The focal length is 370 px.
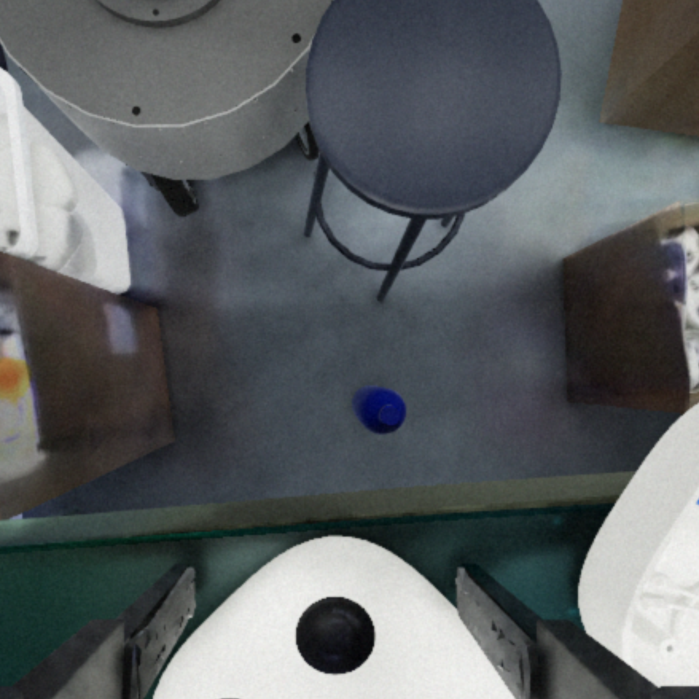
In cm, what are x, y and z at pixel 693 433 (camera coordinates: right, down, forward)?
(9.6, 2.7, 11.1)

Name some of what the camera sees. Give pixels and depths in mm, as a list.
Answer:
- blue bottle (365, 413): 675 mm
- stool (433, 88): 487 mm

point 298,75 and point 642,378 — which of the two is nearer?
point 298,75

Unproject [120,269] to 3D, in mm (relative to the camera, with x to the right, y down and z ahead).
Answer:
(-520, -160, 804)

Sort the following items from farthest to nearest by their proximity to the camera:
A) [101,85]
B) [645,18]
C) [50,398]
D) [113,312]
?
1. [645,18]
2. [113,312]
3. [101,85]
4. [50,398]

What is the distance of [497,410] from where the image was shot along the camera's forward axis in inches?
35.63

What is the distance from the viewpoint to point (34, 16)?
1.799 feet

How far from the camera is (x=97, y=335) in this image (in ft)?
1.926

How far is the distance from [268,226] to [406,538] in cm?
87.1

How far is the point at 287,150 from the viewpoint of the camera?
2.994 ft

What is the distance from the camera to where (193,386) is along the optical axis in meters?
0.841

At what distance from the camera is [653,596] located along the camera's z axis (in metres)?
0.120

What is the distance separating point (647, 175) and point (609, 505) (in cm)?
112.3

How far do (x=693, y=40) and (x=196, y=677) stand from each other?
1110 mm

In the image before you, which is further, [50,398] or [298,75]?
[298,75]

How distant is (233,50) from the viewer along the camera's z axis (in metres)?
0.571

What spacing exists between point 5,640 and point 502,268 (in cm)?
99.1

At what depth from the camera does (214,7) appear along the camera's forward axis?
0.573 meters
